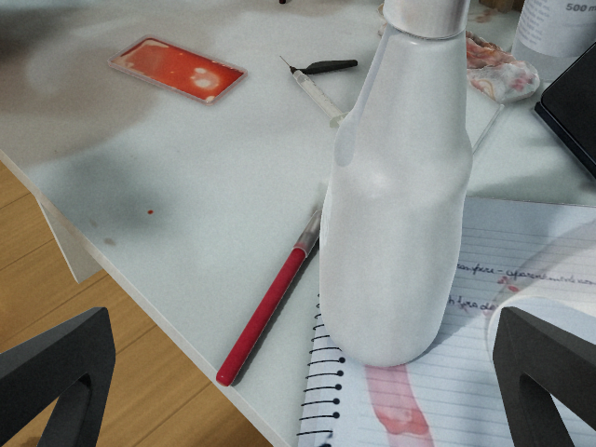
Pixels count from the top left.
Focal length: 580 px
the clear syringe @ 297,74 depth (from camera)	52.3 cm
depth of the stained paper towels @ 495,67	51.4 cm
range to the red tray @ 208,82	52.7 cm
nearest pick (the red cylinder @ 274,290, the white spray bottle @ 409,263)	the white spray bottle
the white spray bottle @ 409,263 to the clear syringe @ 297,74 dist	30.4 cm
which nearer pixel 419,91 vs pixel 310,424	pixel 419,91
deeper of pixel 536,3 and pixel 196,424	pixel 196,424
